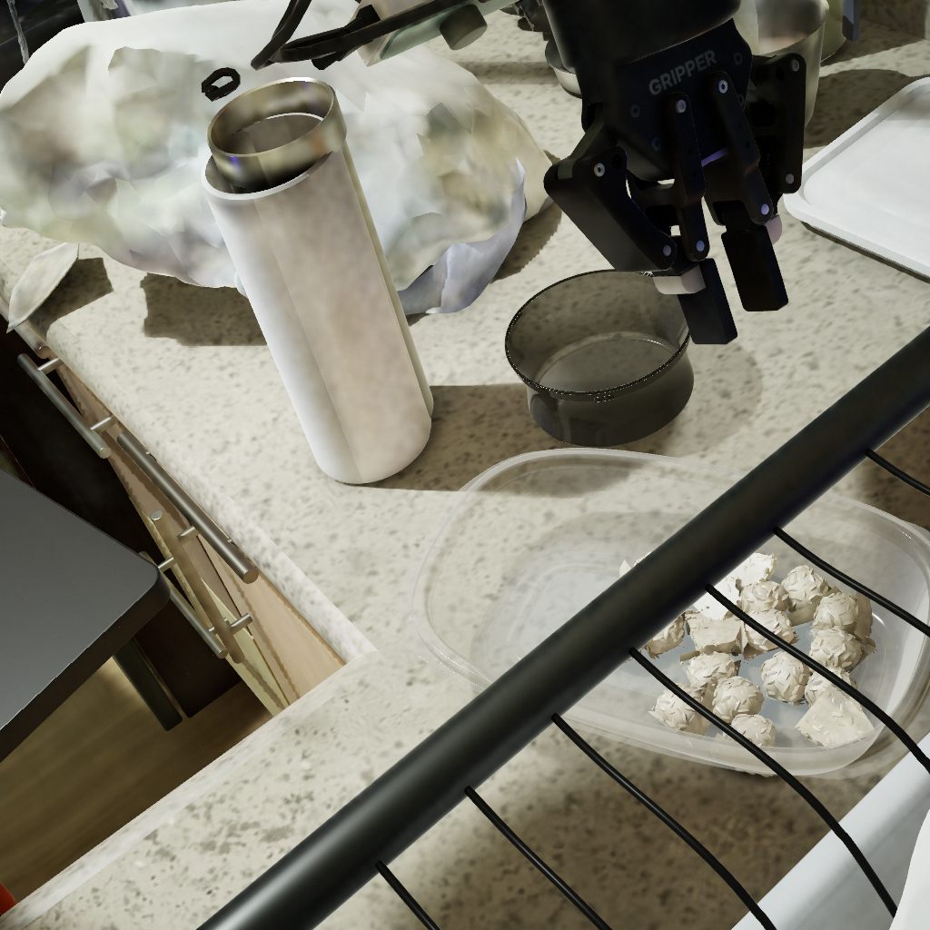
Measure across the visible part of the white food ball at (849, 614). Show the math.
Real size ≈ 2.6 cm
Edge pixels: (818, 605), (872, 622)
Size in pixels = √((872 − 818)² + (622 − 605)²) = 57 px
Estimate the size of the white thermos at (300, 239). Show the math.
Real size ≈ 22.8 cm
Edge pixels: (252, 88), (377, 480)
Size in pixels = √((377 − 252)² + (480 − 88)²) = 411 px
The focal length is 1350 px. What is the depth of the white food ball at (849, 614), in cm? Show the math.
Depth = focal length × real size ÷ size in pixels = 1350 × 2.6 ÷ 57 = 61.6 cm
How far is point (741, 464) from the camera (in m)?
0.735
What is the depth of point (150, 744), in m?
1.815
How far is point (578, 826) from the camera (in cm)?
60.5
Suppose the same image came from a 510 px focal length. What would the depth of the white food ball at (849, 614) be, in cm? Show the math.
Depth = focal length × real size ÷ size in pixels = 510 × 2.6 ÷ 57 = 23.3 cm
